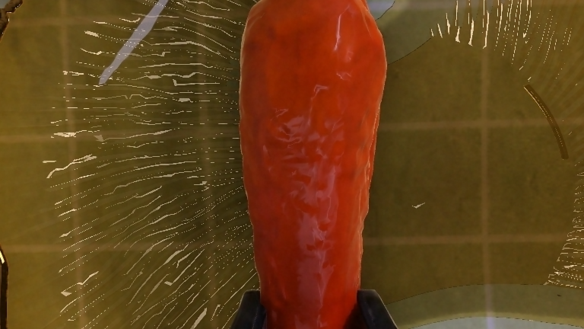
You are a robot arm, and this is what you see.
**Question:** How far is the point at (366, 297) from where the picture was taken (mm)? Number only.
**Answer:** 115

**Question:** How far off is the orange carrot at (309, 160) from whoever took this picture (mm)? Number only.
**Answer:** 100

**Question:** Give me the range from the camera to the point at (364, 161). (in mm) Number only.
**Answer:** 107

